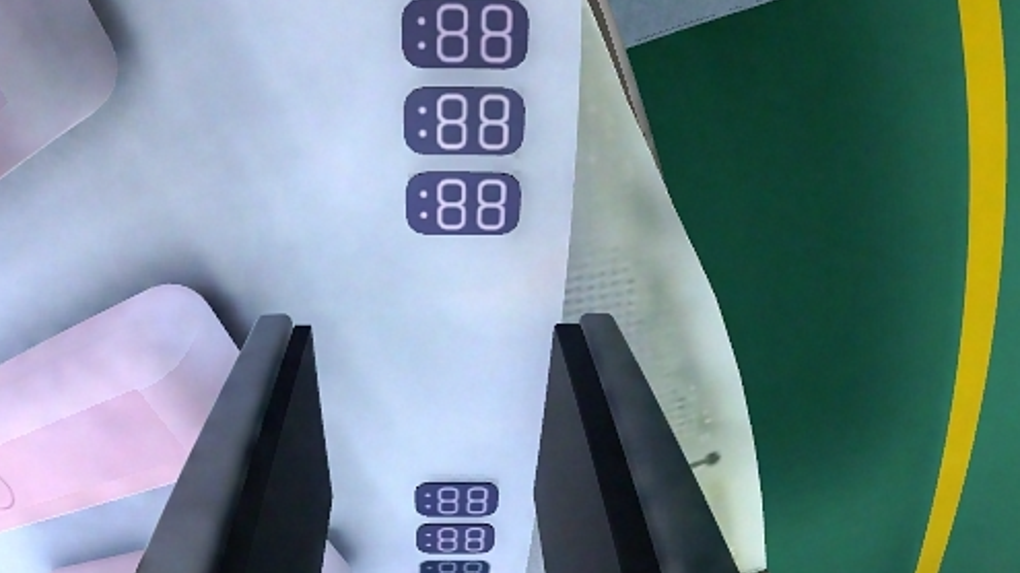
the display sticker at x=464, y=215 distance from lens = 10.4 centimetres
